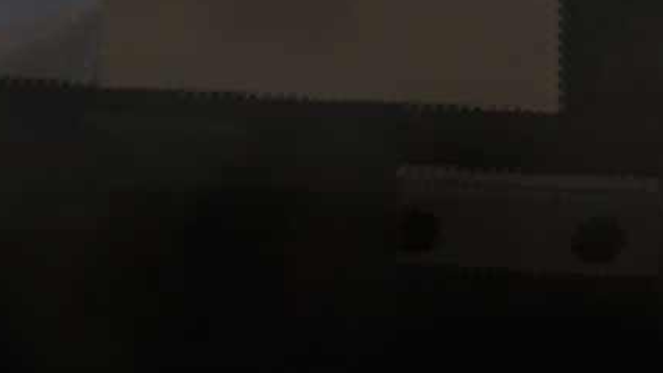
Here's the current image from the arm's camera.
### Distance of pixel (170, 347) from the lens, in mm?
61 mm.

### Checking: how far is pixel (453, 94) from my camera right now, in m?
0.056 m.

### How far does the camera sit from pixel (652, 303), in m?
0.060 m.

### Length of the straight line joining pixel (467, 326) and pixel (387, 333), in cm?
0.4 cm.

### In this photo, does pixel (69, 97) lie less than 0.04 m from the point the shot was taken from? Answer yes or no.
No.

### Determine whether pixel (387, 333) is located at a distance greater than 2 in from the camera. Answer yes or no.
Yes.

